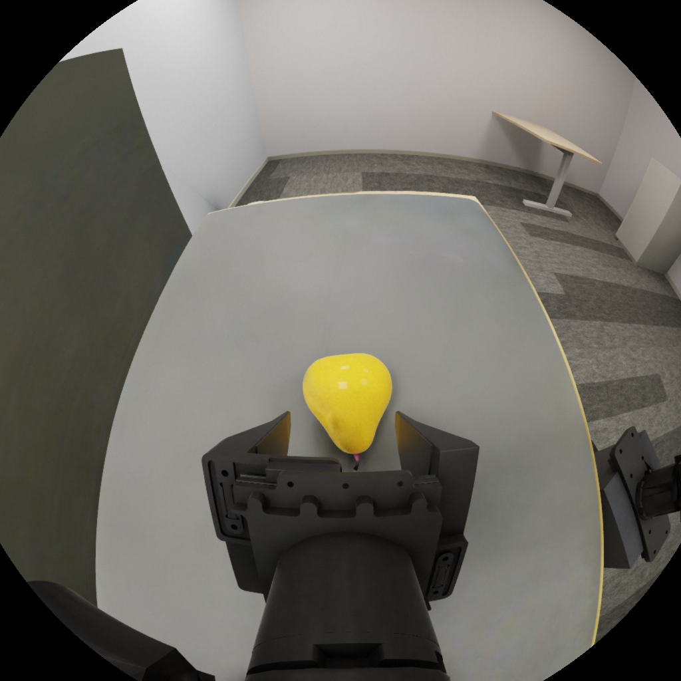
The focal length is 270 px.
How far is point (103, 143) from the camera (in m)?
0.31
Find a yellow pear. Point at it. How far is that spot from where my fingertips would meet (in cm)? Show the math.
Where the fingertips would meet: at (343, 420), depth: about 18.5 cm
Yellow pear: at (354, 412), depth: about 20.4 cm
Ahead = object depth - fingertip depth = 20.4 - 18.5 = 1.9 cm
Right of the fingertips: about 0.9 cm
Down from the fingertips: about -0.1 cm
Total distance = sqrt(ahead^2 + right^2 + down^2) = sqrt(1.9^2 + 0.9^2 + (-0.1)^2) = 2.1 cm
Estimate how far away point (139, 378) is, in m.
0.30
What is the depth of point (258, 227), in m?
0.46
